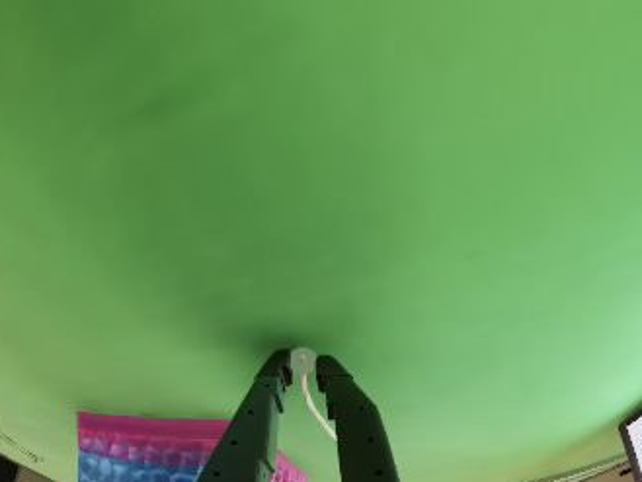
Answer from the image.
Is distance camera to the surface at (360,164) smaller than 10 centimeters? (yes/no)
yes

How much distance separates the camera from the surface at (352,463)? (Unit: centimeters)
Looks like 7.6 centimeters.

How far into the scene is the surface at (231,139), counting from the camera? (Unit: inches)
Approximately 2.5 inches.

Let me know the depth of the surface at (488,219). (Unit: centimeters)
It's roughly 7.9 centimeters from the lens.

